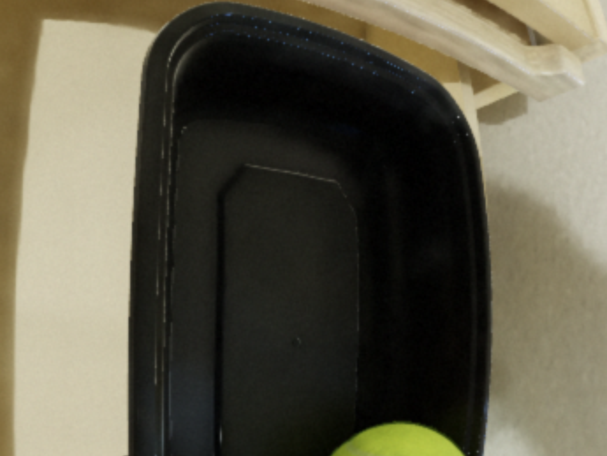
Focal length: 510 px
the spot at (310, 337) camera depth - 19.5 centimetres
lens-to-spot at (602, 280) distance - 32.9 centimetres
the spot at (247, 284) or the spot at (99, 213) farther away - the spot at (99, 213)
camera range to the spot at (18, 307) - 23.8 centimetres
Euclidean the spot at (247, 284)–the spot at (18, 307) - 14.3 centimetres
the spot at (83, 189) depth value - 26.8 centimetres
